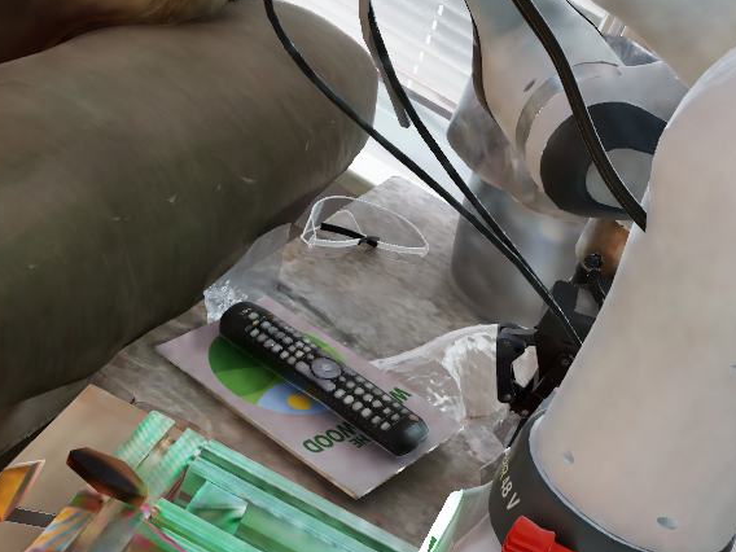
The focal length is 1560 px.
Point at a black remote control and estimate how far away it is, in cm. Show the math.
Pixel: (363, 408)
Opposite edges: (225, 309), (419, 444)
Size in the image = sqrt((419 - 225)**2 + (444 - 309)**2) = 236 px
Real size ~ 21.1 cm
Depth = focal length * real size / size in the image = 1560 * 21.1 / 236 = 139.5 cm
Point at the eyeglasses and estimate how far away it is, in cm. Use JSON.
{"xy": [391, 232], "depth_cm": 163.9}
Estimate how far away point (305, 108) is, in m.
1.541
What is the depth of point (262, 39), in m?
1.576
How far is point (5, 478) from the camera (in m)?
0.815
